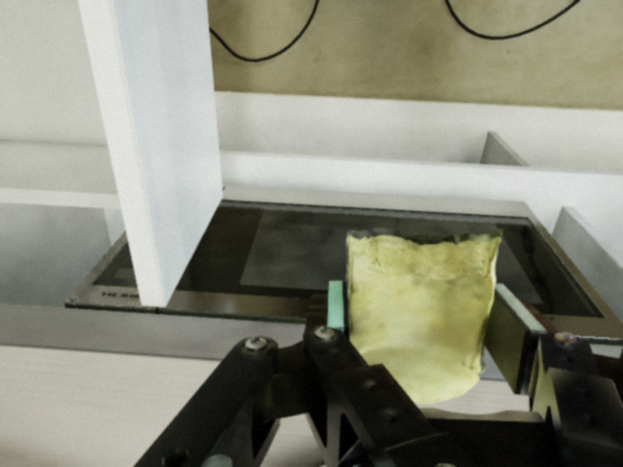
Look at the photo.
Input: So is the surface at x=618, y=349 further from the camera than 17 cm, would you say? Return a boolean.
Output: True
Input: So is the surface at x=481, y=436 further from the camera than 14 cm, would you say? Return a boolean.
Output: False
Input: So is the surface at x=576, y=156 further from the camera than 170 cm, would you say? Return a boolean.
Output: False
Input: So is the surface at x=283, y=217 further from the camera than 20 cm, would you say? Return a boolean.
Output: True
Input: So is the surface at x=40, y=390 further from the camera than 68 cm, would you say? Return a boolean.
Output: False
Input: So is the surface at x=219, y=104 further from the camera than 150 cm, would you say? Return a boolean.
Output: False
